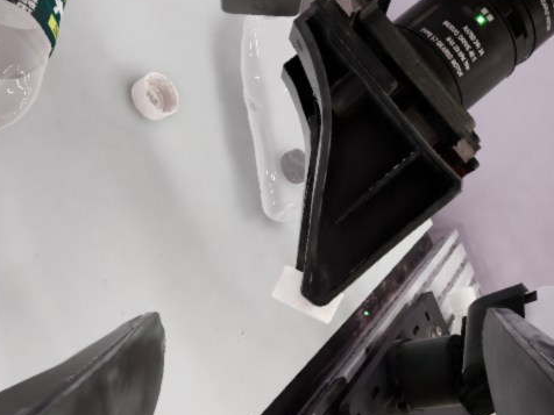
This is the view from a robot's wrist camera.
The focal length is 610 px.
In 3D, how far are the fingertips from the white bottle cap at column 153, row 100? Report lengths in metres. Approx. 0.328 metres
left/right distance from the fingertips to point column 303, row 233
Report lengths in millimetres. Left: 13 millimetres
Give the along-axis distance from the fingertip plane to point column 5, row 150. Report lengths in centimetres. Approx. 17.0 centimetres
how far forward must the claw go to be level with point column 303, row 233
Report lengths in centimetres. Approx. 11.7 centimetres
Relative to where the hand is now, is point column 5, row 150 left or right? Left
